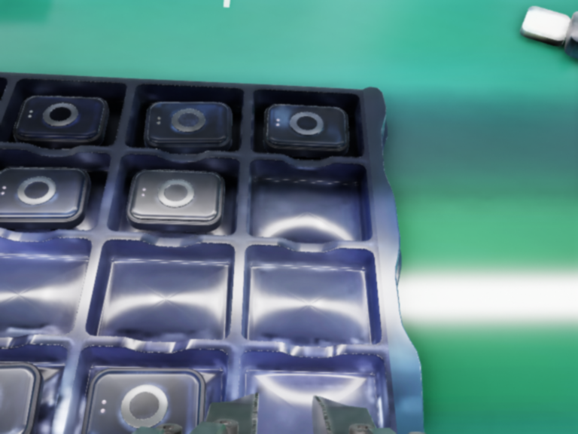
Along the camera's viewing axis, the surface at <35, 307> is 13.1 inches out.
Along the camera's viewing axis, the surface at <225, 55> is 18.8 inches out.
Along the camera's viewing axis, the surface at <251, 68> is 18.5 inches out.
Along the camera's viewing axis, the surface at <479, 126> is 17.6 inches out.
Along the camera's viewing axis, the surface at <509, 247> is 15.3 inches out.
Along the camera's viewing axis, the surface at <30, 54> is 18.3 inches out.
